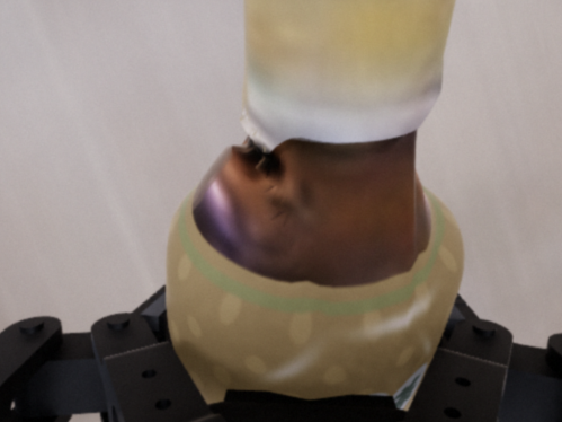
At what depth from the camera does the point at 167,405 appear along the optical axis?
0.236ft

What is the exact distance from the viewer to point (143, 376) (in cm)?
7.9

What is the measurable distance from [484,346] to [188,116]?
0.205 m

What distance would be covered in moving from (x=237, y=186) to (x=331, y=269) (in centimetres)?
2.2

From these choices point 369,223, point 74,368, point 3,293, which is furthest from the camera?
point 3,293

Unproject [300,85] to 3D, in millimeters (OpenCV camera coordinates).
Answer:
(3, -18, 63)

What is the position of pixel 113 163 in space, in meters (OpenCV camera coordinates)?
(-0.097, -0.028, 0.261)

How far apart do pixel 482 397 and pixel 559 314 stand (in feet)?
0.795

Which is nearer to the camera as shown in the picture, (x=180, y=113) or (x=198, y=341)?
(x=198, y=341)

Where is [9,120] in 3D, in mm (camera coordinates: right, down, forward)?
(-155, -52, 259)

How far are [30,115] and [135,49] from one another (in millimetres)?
71

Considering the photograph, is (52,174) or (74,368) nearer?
(74,368)

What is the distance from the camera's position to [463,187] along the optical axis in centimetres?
26.1

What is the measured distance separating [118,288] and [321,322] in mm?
223

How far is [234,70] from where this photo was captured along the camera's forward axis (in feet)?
0.831

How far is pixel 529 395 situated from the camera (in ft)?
0.318

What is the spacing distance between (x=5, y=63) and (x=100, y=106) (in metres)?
0.058

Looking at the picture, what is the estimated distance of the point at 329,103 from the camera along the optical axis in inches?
2.50

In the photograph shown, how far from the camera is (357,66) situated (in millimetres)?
60

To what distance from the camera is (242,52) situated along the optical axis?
252mm

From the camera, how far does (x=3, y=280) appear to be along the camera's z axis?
10.72 inches

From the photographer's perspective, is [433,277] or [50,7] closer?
[433,277]

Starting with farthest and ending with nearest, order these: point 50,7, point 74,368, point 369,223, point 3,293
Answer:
point 3,293, point 50,7, point 74,368, point 369,223
